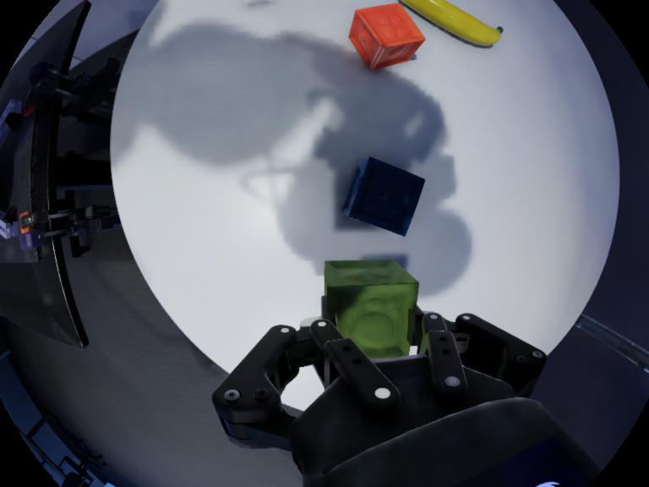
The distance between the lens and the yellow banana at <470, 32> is 190 mm.
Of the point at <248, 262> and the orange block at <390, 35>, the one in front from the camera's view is the orange block at <390, 35>.
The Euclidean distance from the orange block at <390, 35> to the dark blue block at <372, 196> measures 165 mm.
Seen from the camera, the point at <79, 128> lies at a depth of 822 mm.
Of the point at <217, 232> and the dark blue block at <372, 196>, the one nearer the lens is the dark blue block at <372, 196>.
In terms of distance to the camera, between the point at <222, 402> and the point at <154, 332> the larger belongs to the point at <154, 332>.
